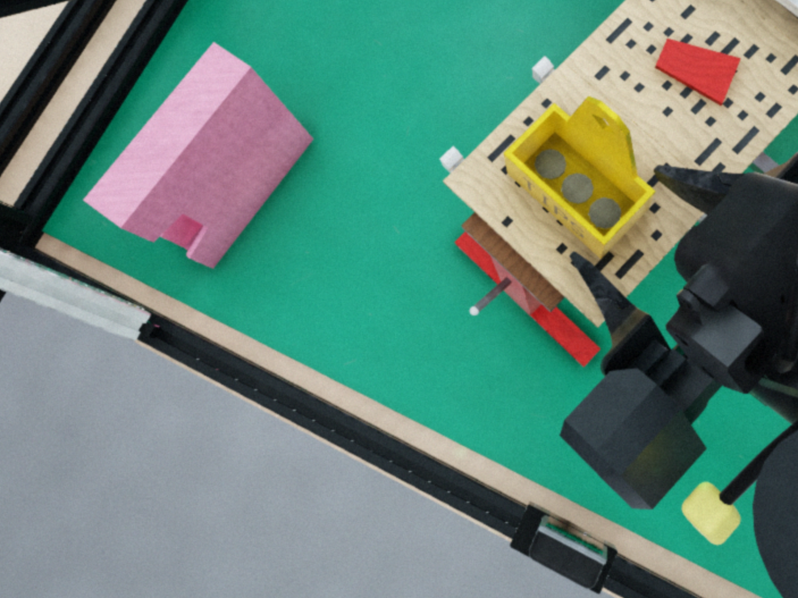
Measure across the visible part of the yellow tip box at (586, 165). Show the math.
Actual size ≈ 6.9 cm
Edges: (537, 119), (640, 217)
Apparent size = √((640 − 537)² + (217 − 119)²) = 142 px
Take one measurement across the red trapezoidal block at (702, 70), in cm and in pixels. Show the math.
Actual size ≈ 4.0 cm
Edges: (660, 53), (730, 81)
Apparent size = √((730 − 660)² + (81 − 53)²) = 75 px
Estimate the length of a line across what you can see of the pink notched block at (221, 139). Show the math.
Actual size ≈ 11.4 cm
Edges: (145, 238), (265, 83)
Apparent size = √((265 − 145)² + (238 − 83)²) = 196 px
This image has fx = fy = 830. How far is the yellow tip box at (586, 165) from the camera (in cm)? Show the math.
Depth = focal length × actual size / apparent size = 830 × 6.9 / 142 = 40.3 cm
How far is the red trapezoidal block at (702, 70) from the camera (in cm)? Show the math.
Depth = focal length × actual size / apparent size = 830 × 4.0 / 75 = 44.3 cm
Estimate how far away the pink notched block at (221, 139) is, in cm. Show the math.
Depth = focal length × actual size / apparent size = 830 × 11.4 / 196 = 48.3 cm
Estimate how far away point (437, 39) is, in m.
0.62
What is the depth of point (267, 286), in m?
0.57
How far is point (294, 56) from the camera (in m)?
0.62
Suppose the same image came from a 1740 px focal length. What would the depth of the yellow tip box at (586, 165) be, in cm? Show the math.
Depth = focal length × actual size / apparent size = 1740 × 6.9 / 142 = 84.5 cm
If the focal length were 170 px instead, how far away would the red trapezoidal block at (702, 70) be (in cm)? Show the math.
Depth = focal length × actual size / apparent size = 170 × 4.0 / 75 = 9.1 cm
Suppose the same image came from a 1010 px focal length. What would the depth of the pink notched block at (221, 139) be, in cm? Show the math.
Depth = focal length × actual size / apparent size = 1010 × 11.4 / 196 = 58.7 cm
